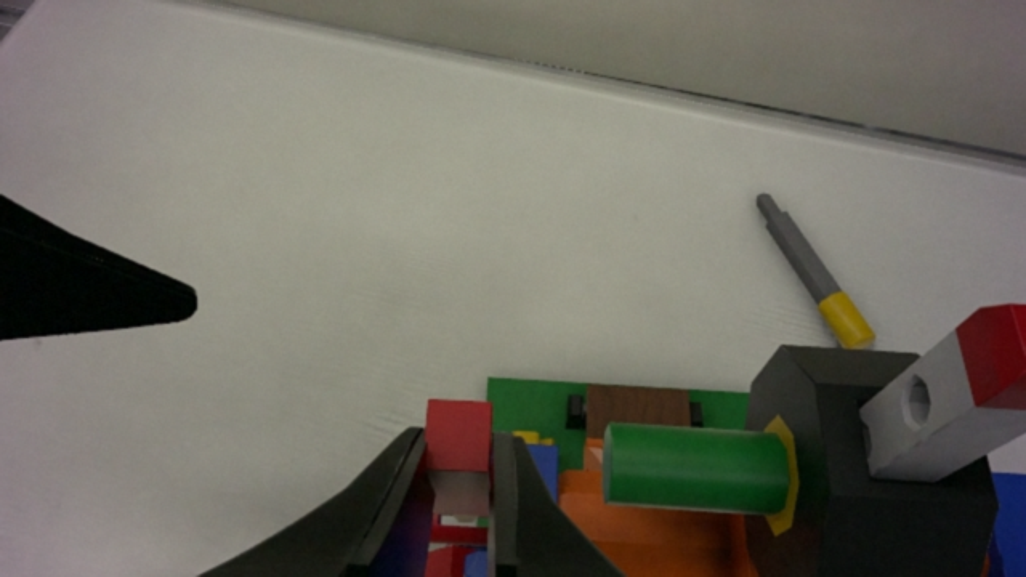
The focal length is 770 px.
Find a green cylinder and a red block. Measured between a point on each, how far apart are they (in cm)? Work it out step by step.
Green cylinder: at (727, 481), depth: about 14.4 cm
Red block: at (459, 496), depth: about 15.0 cm
Difference across the image: about 5.1 cm
Depth difference = 15.0 - 14.4 = 0.6 cm
Total distance = sqrt(difference across the image^2 + depth difference^2) = sqrt(5.1^2 + 0.6^2) = 5.1 cm
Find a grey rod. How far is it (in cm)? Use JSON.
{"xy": [807, 266], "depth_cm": 46.8}
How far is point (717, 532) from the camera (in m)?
0.191
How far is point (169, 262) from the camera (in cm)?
47.4
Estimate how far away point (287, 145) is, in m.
0.523
